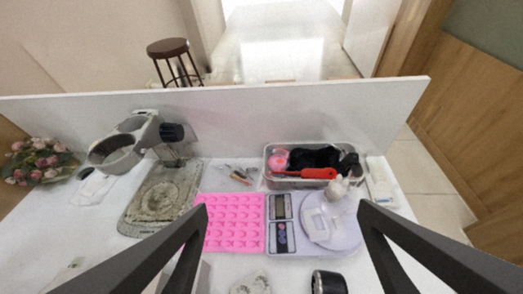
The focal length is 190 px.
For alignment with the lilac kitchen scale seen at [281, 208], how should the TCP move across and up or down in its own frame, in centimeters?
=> 3.0 centimetres to the right; 25.3 centimetres down
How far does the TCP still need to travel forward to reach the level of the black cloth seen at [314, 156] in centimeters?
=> 36.7 centimetres
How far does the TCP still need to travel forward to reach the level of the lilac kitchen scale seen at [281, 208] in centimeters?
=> 26.9 centimetres
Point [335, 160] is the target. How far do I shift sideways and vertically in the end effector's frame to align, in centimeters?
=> 17.2 centimetres to the right; 16.1 centimetres down
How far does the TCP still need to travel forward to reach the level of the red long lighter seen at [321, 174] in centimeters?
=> 31.5 centimetres
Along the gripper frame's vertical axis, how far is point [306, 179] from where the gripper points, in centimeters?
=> 18.2 centimetres down
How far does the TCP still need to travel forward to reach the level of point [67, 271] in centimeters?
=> 8.5 centimetres
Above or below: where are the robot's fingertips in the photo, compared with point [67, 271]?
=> above
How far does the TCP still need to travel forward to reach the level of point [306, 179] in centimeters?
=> 29.4 centimetres
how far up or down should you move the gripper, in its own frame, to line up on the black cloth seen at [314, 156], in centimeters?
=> 15.8 centimetres down
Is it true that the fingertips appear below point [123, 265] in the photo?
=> no
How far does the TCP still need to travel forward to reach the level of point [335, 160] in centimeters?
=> 35.2 centimetres
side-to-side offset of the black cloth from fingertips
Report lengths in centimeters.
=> 12.0 centimetres to the right
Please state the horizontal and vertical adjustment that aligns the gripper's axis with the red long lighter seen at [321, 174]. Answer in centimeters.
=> 12.9 centimetres to the right; 18.1 centimetres down
